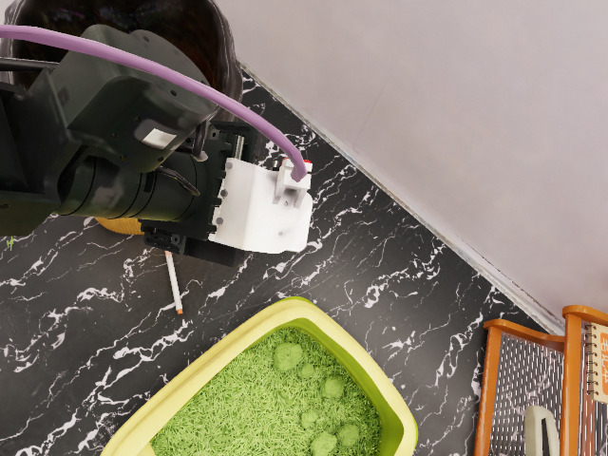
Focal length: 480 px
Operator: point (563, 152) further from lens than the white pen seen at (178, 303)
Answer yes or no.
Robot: no
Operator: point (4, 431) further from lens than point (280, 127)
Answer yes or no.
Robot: no
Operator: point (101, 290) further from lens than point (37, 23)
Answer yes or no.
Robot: yes
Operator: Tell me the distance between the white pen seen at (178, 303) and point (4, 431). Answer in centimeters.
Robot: Around 27.2 cm, point to point.
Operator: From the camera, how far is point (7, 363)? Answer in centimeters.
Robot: Around 66.0 cm.
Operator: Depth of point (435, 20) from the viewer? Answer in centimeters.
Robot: About 61.5 cm from the camera.
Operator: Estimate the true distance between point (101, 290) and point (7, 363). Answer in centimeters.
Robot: About 15.2 cm, straight-line.
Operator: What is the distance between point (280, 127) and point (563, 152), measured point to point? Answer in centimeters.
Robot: Estimated: 48.6 cm.
